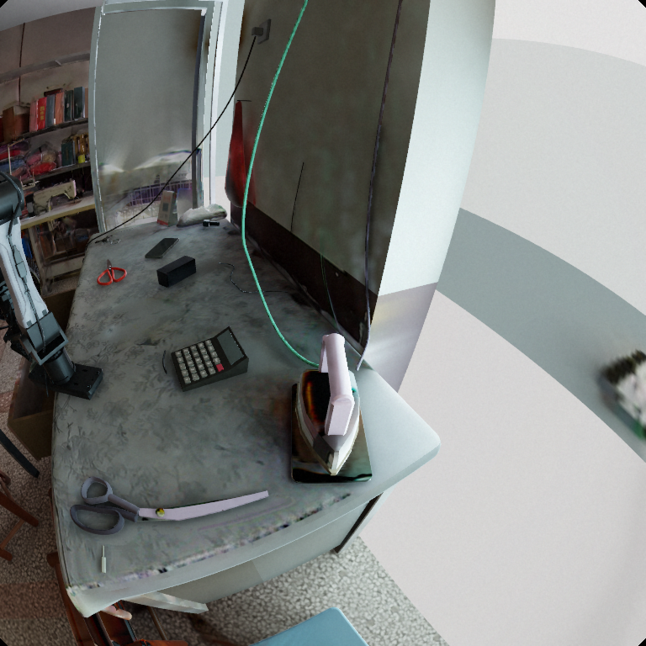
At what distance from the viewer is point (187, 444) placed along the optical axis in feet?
1.504

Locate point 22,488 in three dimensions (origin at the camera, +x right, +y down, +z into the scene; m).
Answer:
(-1.492, 0.820, 0.860)

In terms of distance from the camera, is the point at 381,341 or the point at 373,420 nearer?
the point at 373,420

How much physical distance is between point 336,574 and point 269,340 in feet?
3.219

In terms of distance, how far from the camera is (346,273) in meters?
0.706

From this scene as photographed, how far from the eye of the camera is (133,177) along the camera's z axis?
1.208 m

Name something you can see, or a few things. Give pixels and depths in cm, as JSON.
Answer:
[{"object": "steam iron", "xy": [330, 401], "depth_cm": 40.4}, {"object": "wooden chair", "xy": [31, 519], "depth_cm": 73.0}, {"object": "upright rectangular packet", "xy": [171, 216], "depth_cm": 124.5}, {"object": "iron rest plate", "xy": [356, 463], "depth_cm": 46.4}, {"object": "tailor shears", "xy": [132, 516], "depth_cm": 32.5}, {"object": "red hanging bag", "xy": [232, 193], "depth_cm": 107.0}]

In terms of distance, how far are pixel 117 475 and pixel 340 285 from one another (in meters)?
0.616

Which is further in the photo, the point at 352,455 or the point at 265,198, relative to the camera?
the point at 265,198

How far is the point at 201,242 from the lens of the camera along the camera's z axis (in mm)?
1131

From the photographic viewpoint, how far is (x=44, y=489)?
91.3 centimetres

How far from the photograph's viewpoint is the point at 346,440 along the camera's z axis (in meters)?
0.441

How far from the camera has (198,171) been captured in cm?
134.8

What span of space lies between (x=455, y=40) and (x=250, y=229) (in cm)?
100.4

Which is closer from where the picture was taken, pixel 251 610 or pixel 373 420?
pixel 373 420

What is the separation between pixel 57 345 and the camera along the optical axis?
0.455 metres

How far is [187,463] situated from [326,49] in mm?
901

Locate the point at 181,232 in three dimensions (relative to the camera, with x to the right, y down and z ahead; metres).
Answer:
(-0.612, -0.390, 1.210)
